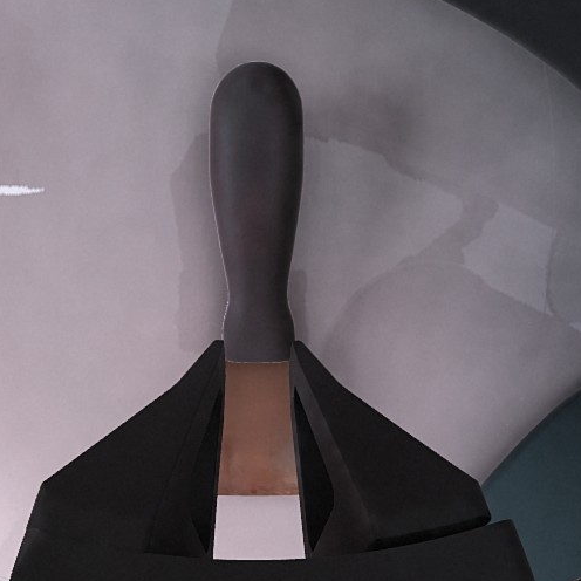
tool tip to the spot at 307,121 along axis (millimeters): 65
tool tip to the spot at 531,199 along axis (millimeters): 63
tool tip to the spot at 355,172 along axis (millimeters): 59
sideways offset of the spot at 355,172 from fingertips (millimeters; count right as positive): +42
